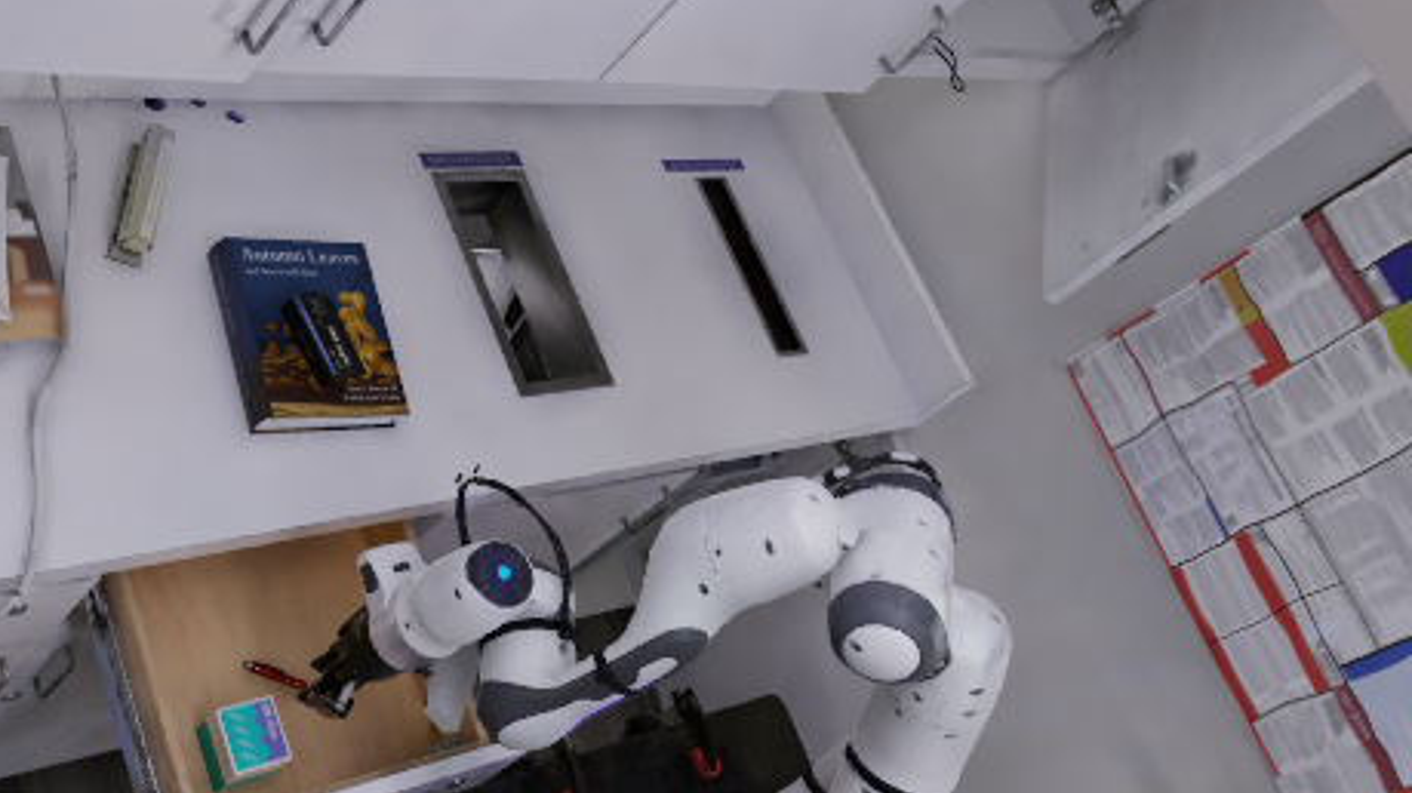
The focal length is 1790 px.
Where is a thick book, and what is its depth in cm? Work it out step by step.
Position in the image: (281, 382)
Edges: (284, 240), (331, 429)
Apparent size = sqrt((331 - 284)^2 + (429 - 240)^2) = 195 px
Actual size ≈ 23.9 cm
Depth = focal length * actual size / apparent size = 1790 * 23.9 / 195 = 219.4 cm
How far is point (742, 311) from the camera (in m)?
2.655
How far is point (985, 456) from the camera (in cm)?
270.0
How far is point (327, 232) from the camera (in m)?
2.279
